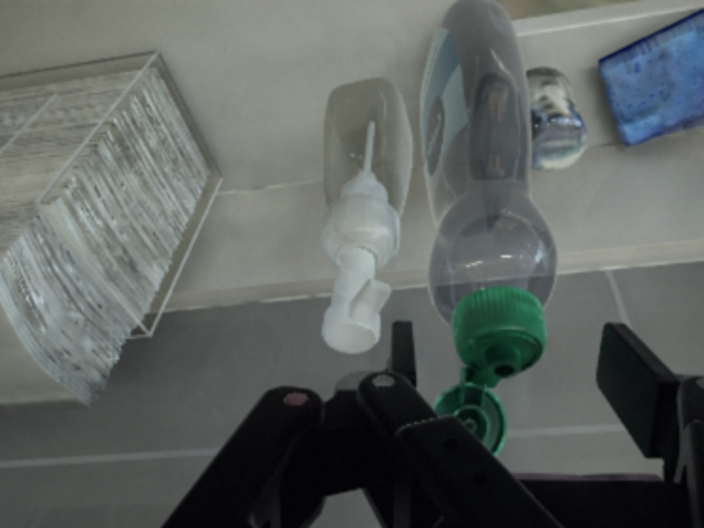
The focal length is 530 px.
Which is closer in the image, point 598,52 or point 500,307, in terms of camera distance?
point 500,307

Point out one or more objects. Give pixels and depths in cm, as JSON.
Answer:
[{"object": "dish soap bottle", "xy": [492, 224], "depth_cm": 18.1}, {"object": "clear case", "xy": [133, 207], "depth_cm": 30.8}, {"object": "blue sponge", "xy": [680, 93], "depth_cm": 31.3}, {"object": "clear pump soap bottle", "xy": [375, 163], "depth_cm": 28.8}]

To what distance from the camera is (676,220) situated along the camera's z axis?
0.298 metres

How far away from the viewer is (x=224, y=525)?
3.18 inches

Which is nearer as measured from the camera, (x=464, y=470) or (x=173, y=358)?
(x=464, y=470)

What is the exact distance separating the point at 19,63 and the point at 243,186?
0.511ft

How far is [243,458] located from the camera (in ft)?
0.311

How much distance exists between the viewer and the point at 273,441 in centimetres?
9.9

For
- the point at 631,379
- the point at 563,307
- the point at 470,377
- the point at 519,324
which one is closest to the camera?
the point at 631,379

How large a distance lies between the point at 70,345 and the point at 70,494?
85 millimetres

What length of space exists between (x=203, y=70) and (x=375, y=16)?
11.7cm

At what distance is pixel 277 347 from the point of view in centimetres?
32.6

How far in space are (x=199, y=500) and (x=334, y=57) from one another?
30.0cm

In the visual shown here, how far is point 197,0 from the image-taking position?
0.319 m

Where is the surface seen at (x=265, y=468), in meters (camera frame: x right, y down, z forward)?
(-0.014, 0.035, 0.092)

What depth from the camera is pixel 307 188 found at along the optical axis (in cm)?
40.4

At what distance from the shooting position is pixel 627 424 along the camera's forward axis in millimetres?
137

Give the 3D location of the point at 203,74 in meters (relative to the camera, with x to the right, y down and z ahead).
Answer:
(-0.095, -0.122, 0.353)
